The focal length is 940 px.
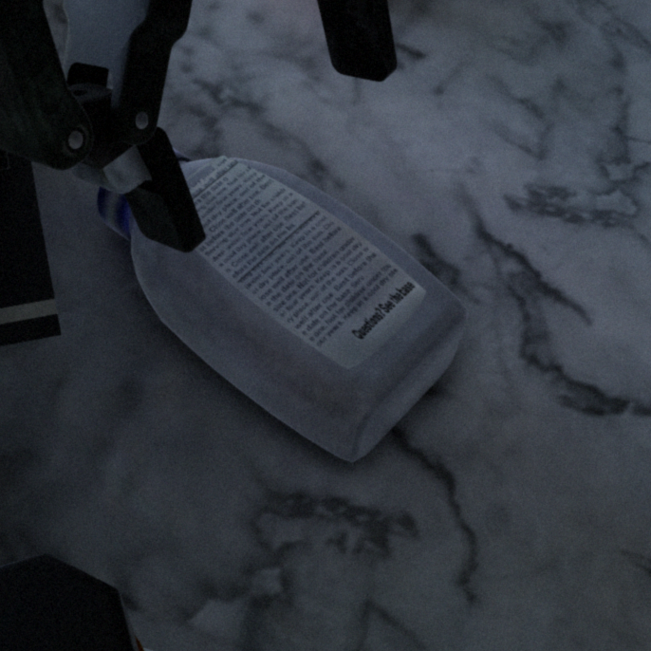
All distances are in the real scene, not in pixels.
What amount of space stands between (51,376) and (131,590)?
0.085 metres

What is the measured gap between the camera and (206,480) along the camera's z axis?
31.2 centimetres

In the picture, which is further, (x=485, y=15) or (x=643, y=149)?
(x=485, y=15)

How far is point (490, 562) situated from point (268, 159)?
18.8 centimetres

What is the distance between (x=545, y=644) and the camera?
29.1 cm

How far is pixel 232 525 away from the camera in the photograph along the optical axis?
0.998 feet

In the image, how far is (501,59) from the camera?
438 millimetres

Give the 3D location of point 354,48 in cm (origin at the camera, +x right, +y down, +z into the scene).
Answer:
(0.9, -8.6, 29.6)

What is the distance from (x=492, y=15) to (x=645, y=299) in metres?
0.168

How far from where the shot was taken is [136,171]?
0.767ft

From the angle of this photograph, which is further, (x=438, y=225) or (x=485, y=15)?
(x=485, y=15)

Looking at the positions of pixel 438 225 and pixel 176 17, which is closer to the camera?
pixel 176 17

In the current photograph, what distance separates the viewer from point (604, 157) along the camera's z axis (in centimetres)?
40.8

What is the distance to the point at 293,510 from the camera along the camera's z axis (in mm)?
309

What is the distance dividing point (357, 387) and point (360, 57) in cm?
10.3

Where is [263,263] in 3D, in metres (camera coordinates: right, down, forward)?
(-0.021, -0.020, 0.310)

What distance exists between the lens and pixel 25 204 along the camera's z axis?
1.218 ft

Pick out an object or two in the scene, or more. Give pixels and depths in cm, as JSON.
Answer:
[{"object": "white bottle", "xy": [263, 298], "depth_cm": 30.3}]
